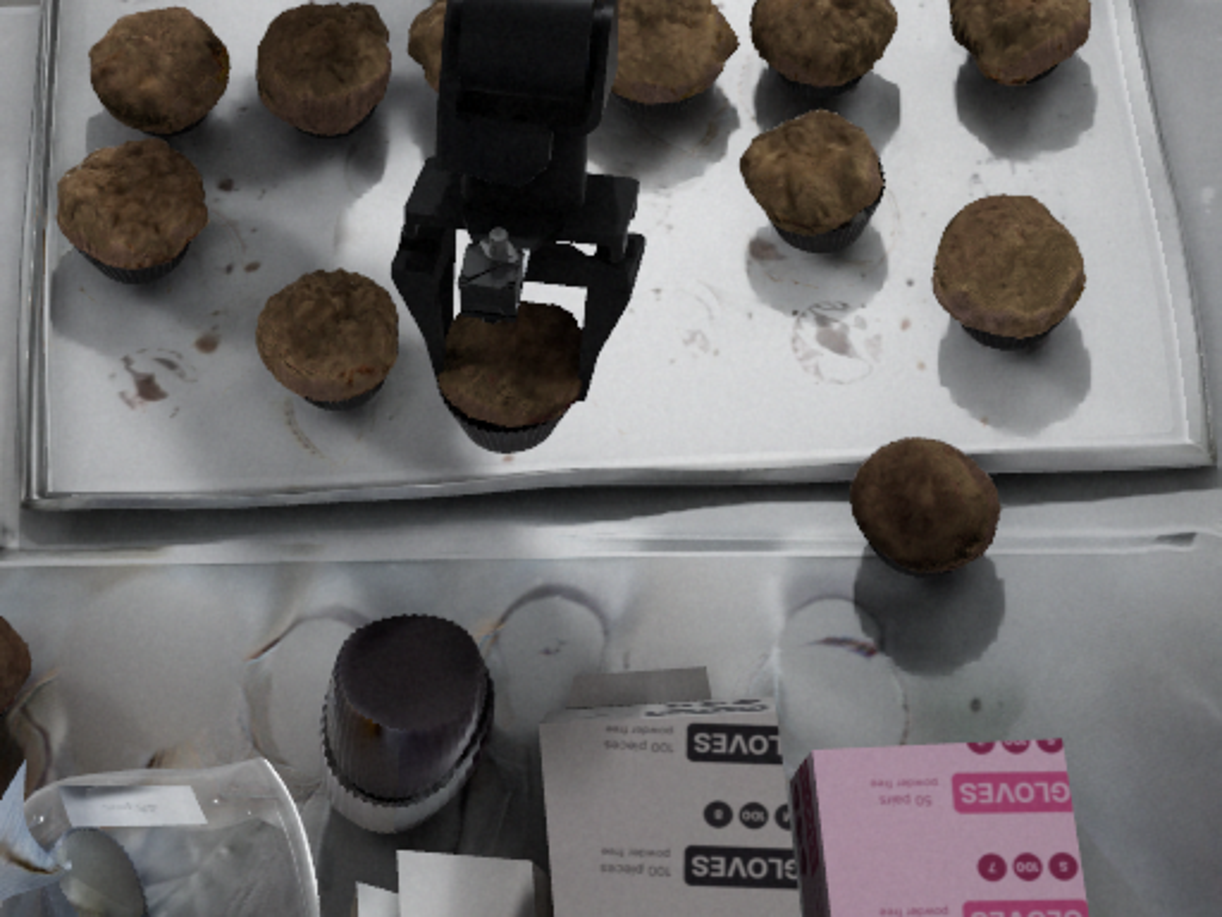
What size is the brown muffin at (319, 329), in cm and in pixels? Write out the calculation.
Real size ~ 7.6 cm
Endpoints: (267, 300), (391, 369)
Size in pixels = sqrt((391 - 267)**2 + (369 - 300)**2) = 142 px
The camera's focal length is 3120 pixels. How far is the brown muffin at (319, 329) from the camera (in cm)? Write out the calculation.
Distance = focal length * real size / size in pixels = 3120 * 7.6 / 142 = 167.0 cm
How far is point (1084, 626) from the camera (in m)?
1.563
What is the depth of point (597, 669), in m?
1.555
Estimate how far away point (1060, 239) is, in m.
1.610
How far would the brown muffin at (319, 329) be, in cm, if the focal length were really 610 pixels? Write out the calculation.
Distance = focal length * real size / size in pixels = 610 * 7.6 / 142 = 32.6 cm
